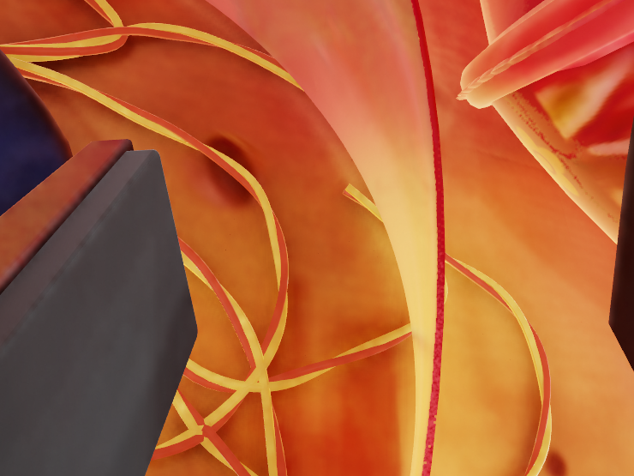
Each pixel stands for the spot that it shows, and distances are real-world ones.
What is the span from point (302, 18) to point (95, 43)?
7.2 cm

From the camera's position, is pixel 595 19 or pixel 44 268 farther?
pixel 595 19

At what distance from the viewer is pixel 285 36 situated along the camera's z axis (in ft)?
0.70

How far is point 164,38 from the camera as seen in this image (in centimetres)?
23.7

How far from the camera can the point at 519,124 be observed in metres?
0.17

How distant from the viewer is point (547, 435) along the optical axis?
8.67 inches

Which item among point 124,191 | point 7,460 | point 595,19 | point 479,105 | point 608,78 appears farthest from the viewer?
point 479,105

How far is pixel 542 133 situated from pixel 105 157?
12.4cm

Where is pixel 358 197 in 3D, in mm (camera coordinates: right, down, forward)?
(14, -14, 234)

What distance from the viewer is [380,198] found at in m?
0.21

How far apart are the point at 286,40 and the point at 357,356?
99mm

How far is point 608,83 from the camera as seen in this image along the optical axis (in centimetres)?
13.6

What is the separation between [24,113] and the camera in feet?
0.52

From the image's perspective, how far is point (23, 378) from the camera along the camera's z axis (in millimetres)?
43

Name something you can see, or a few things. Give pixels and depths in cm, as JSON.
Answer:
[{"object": "tangled red yellow string", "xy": [255, 379], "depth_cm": 19.1}, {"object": "thin curved red strip", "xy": [339, 33], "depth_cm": 15.7}]

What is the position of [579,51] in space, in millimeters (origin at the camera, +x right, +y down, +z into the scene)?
(48, -34, 124)

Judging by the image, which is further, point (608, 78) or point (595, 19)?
point (608, 78)
